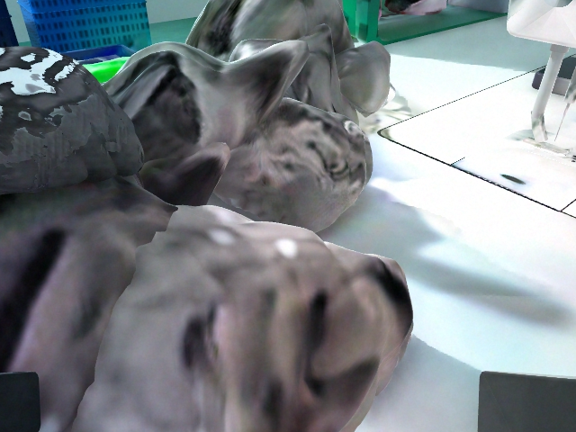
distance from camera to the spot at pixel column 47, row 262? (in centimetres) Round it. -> 11cm
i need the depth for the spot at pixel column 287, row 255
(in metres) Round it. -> 0.13m
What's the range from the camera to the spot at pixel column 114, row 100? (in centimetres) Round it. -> 20cm
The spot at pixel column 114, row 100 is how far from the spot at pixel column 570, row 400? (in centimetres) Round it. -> 19cm
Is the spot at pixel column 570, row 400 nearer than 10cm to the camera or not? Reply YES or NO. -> YES
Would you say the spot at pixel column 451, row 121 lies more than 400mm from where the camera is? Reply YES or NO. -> NO
